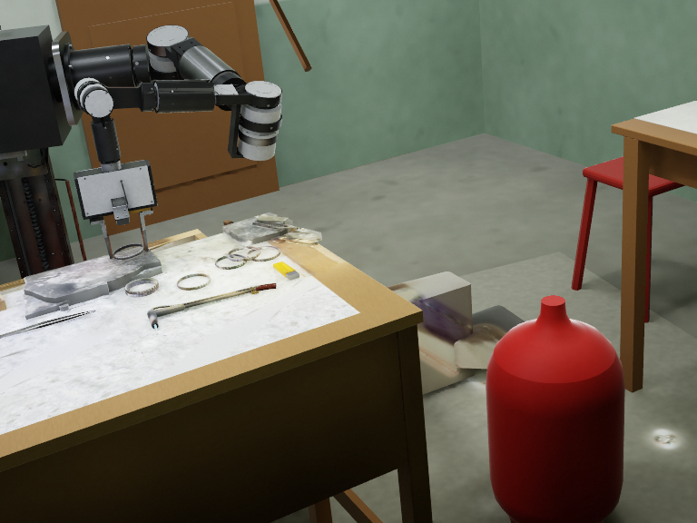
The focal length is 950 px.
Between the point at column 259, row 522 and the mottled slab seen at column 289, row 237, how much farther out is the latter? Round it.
0.4 metres

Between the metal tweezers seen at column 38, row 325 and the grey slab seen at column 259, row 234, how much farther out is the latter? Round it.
0.3 metres

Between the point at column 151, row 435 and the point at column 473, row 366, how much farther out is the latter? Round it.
1.3 metres

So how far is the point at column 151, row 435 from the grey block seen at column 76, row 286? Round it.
0.5 metres

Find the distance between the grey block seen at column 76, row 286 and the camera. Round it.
1.8 metres

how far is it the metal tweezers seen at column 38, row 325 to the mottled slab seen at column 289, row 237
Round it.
0.5 metres

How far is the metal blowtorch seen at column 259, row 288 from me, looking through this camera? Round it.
1.7 metres

